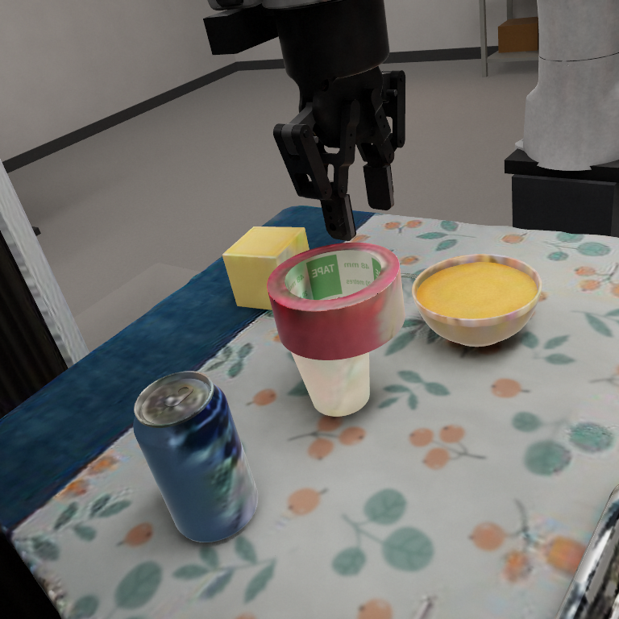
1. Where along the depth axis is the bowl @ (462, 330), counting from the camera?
55.0 centimeters.
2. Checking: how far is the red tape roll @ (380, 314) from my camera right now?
46.8 centimeters.
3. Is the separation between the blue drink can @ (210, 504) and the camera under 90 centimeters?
Yes.
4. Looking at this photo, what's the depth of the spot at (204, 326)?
71.2 centimeters.
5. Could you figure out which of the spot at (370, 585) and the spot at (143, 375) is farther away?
The spot at (143, 375).
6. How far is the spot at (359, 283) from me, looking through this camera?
53.8 centimeters.
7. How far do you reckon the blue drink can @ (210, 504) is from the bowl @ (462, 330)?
26.2 centimeters.
